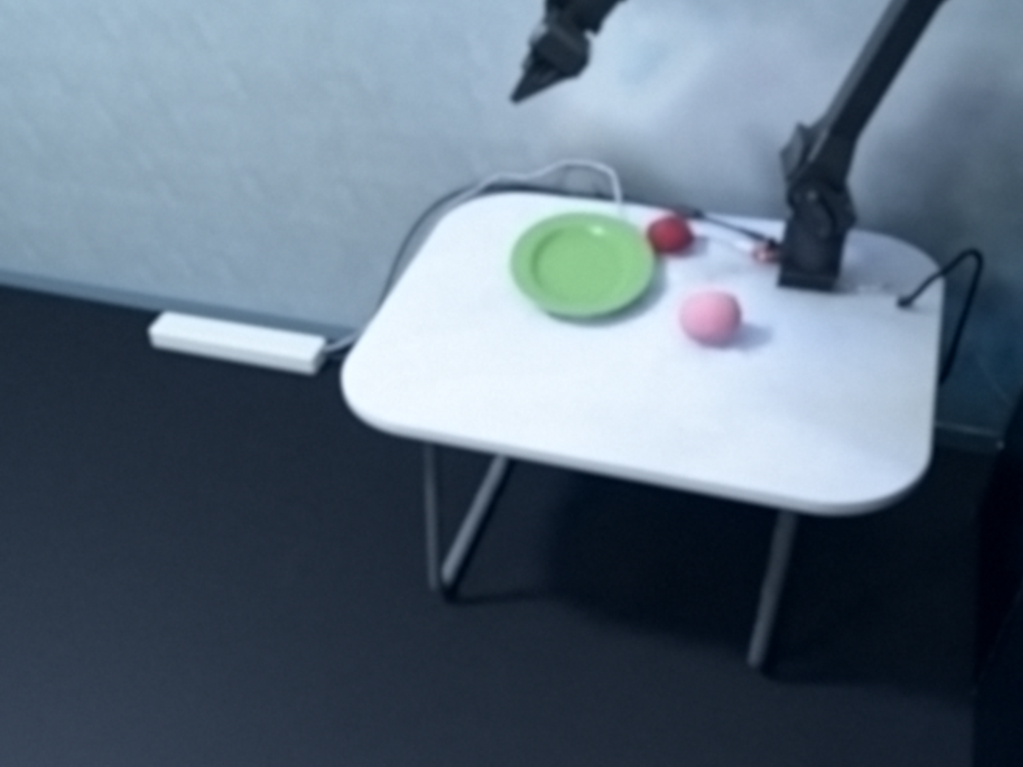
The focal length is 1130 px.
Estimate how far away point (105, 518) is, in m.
1.607
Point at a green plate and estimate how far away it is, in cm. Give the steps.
Position in the image: (586, 257)
Endpoints: (507, 263), (653, 263)
Apparent size = 653 - 507 = 146 px
Real size ~ 16.9 cm
Depth = focal length * real size / apparent size = 1130 * 16.9 / 146 = 130.8 cm
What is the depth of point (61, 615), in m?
1.478
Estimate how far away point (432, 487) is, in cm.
130.1
